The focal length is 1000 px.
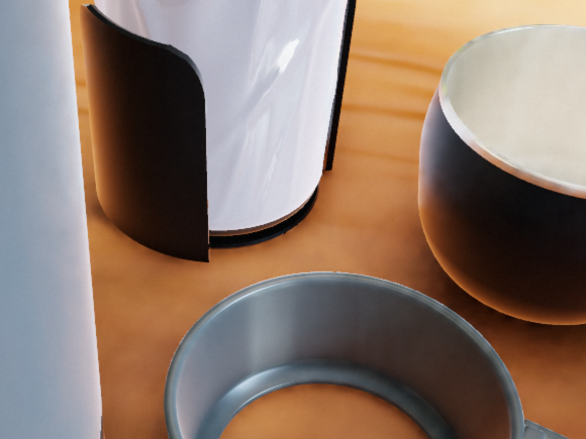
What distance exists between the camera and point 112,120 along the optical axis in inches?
10.31

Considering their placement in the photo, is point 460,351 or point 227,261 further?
point 227,261

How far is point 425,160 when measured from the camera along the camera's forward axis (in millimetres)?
261

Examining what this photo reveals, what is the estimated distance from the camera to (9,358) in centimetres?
14.6

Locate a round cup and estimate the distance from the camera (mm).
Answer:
(559, 135), 301 mm

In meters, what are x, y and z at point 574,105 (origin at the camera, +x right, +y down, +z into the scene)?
(0.081, -0.033, 0.295)

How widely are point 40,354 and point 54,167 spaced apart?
0.032 m

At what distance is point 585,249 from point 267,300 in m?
0.075

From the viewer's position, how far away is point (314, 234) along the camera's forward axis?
0.295 metres

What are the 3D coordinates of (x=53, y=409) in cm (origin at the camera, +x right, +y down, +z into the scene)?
(-4.1, 3.2, 16.7)

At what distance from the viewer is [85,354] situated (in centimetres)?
18.2

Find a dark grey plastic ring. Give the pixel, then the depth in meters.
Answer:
(413, 334), 0.241 meters

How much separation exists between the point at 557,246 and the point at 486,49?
0.218 ft

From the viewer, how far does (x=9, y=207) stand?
0.133 meters

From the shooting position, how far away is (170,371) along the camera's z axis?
8.37 inches

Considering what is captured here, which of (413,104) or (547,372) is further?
(413,104)

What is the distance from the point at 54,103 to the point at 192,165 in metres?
0.117

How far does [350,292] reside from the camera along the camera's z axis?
0.241m

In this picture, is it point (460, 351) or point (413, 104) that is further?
point (413, 104)
